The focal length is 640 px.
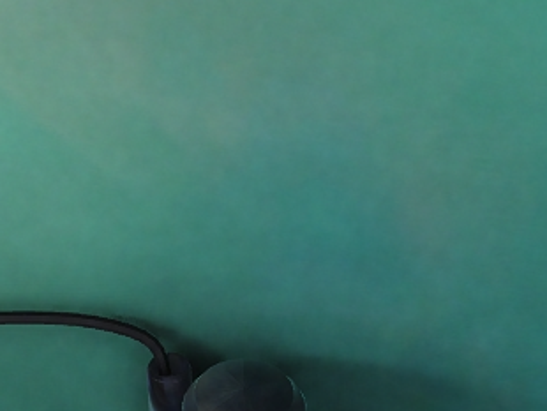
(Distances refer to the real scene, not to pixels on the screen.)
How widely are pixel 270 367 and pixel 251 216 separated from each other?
1.84 inches

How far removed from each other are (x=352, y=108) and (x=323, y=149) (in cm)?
1.4

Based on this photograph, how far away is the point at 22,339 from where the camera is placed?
0.200m

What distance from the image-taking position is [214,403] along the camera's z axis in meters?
0.180

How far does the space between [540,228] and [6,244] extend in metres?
0.158

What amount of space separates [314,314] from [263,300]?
0.017 m

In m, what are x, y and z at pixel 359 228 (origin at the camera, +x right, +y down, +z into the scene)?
(0.025, 0.007, 0.193)

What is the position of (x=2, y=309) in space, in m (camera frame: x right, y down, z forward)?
(-0.085, 0.033, 0.195)

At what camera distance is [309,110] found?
177mm

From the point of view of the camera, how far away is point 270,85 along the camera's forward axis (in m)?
0.173

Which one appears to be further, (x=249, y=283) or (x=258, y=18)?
(x=249, y=283)

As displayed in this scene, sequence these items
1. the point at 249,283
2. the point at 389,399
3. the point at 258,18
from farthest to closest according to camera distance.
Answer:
the point at 389,399 > the point at 249,283 > the point at 258,18

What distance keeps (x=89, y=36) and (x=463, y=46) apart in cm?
9.8

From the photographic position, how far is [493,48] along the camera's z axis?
17.4 centimetres

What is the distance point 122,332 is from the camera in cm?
19.5

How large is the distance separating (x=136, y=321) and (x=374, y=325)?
7.5cm

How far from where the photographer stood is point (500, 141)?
185 millimetres

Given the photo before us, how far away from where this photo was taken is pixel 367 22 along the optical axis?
6.64 inches

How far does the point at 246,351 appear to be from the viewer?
208mm

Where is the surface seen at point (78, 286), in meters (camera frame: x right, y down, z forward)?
(-0.060, 0.025, 0.194)

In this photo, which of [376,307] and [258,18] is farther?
[376,307]

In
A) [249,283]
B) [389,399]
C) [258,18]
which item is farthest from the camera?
[389,399]
